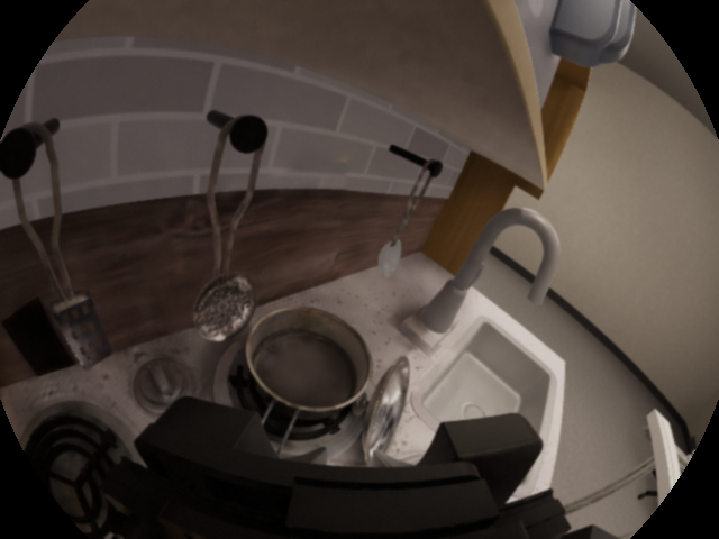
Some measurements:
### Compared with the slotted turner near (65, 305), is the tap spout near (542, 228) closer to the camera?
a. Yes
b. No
b

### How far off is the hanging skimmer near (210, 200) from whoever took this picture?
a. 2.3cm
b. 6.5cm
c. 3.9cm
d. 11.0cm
d

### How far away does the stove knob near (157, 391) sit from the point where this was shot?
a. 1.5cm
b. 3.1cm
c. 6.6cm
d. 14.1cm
d

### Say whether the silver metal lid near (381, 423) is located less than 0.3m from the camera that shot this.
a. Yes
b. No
a

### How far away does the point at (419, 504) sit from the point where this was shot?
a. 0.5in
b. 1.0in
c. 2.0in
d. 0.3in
b

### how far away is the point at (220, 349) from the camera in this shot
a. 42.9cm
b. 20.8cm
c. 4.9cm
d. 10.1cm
b

